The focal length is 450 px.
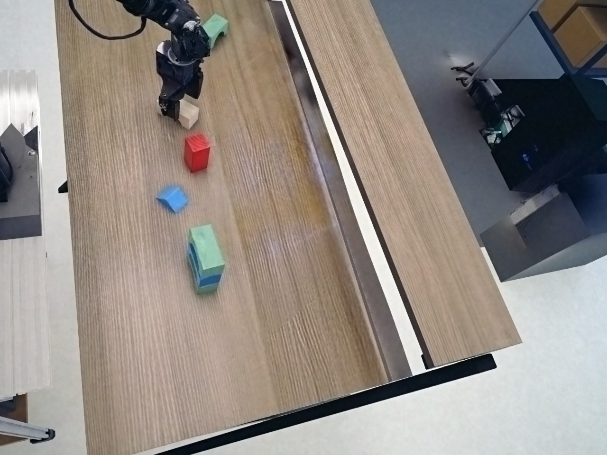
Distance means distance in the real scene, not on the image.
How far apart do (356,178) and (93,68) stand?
19.32 inches

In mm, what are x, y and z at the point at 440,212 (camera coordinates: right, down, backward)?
(198, -22, -653)

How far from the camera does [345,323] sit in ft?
2.238

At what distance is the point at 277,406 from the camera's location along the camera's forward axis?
1.980ft

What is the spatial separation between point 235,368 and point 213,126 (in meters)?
0.408

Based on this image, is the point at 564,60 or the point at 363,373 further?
the point at 564,60

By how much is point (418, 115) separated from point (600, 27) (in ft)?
4.382

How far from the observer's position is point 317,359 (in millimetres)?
646

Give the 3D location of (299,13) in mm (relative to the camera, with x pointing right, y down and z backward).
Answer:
(-6, -363, -765)

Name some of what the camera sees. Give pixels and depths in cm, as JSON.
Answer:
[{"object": "red block", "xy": [194, 147], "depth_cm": 68.0}, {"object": "green arch block", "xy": [213, 260], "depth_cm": 57.5}, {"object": "blue arch block", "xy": [216, 279], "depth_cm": 61.5}, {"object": "blue triangular block", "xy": [179, 199], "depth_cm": 68.8}]

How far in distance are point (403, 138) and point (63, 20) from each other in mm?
627

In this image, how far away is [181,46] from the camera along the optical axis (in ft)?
1.998

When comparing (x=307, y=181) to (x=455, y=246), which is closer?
(x=455, y=246)

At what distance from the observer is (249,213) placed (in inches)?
28.42

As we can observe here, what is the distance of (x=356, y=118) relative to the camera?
692 mm

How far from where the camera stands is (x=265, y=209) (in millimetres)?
733

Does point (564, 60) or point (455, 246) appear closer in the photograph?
point (455, 246)

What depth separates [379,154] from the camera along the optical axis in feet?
2.202
